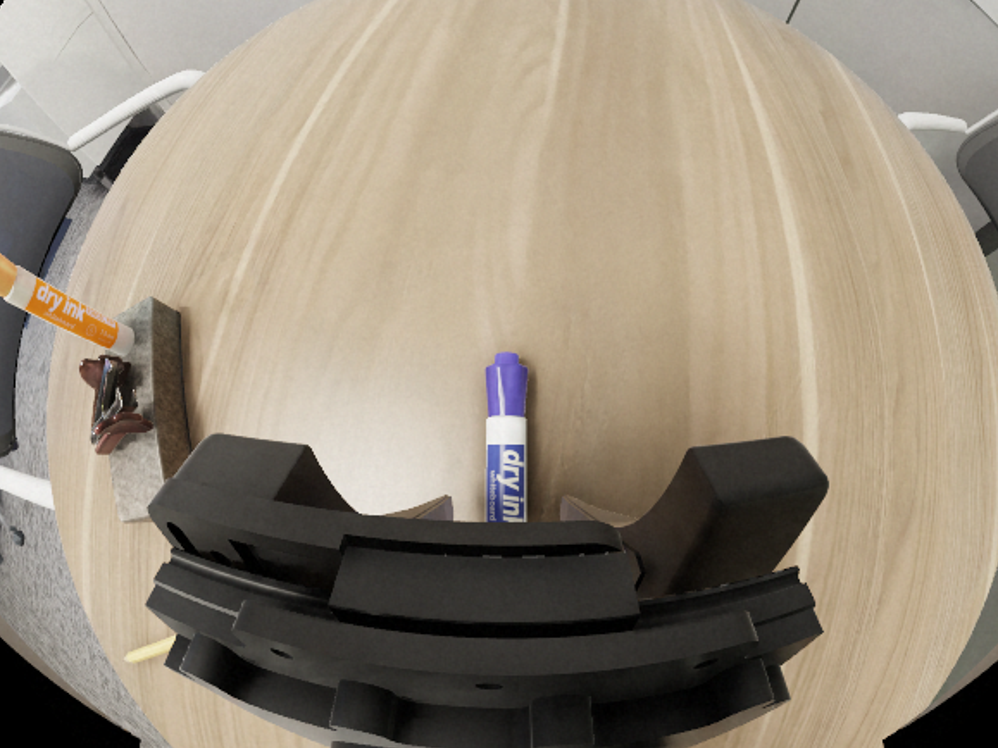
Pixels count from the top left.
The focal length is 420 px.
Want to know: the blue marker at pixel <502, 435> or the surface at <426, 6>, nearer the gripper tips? the blue marker at pixel <502, 435>
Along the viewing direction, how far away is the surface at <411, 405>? approx. 191 millimetres
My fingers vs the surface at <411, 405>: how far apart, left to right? 46 millimetres to the left
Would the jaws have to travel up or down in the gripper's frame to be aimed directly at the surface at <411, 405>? up
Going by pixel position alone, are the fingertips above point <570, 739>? yes
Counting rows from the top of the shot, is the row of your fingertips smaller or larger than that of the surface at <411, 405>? larger
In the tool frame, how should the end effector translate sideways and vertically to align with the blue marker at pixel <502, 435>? 2 millimetres to the left, then 14 millimetres up
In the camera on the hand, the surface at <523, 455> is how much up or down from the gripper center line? 6 millimetres up
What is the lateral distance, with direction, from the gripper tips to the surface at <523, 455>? 7 millimetres to the right
